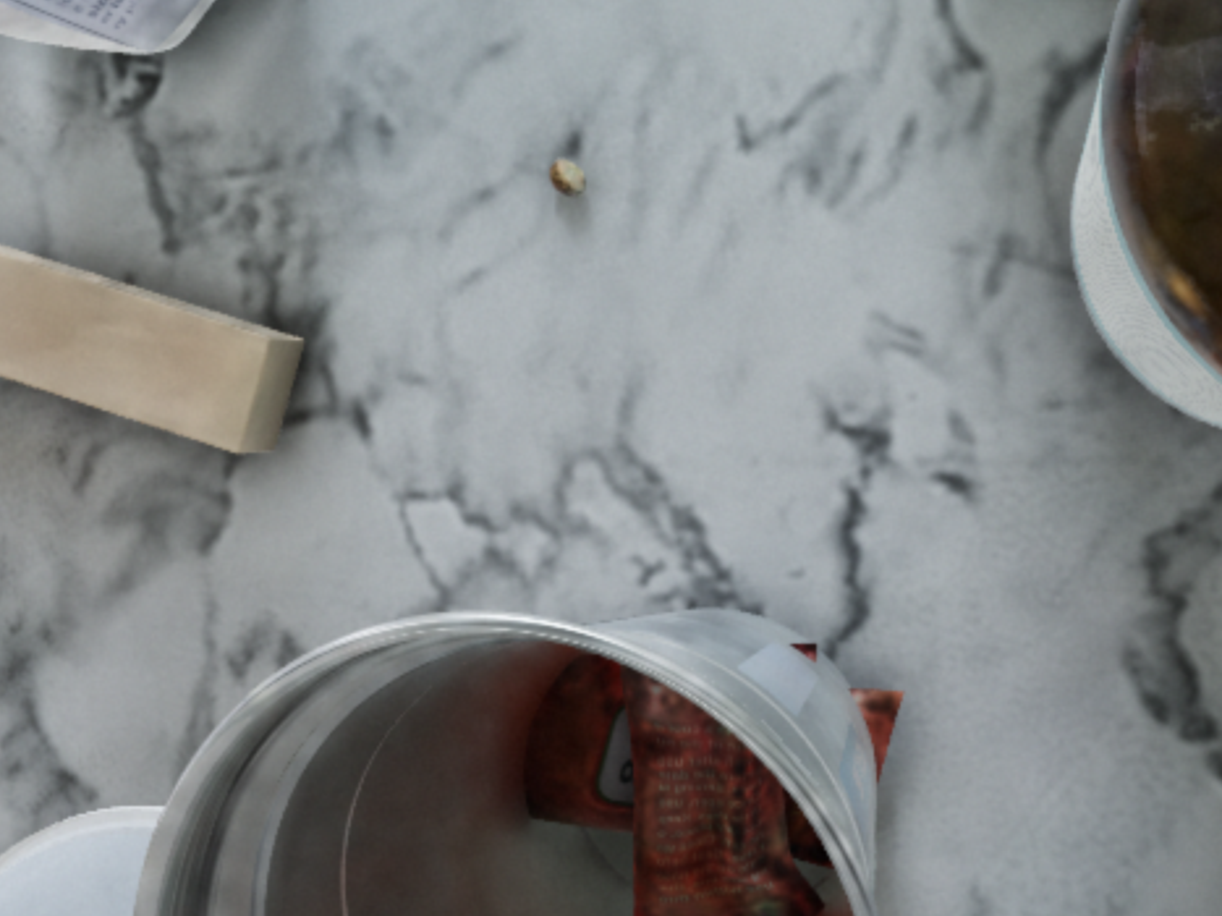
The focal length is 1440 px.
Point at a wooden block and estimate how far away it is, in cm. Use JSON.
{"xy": [113, 357], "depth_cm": 29.6}
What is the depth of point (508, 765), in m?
0.270
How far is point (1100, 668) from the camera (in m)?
0.282
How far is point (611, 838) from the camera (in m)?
0.296
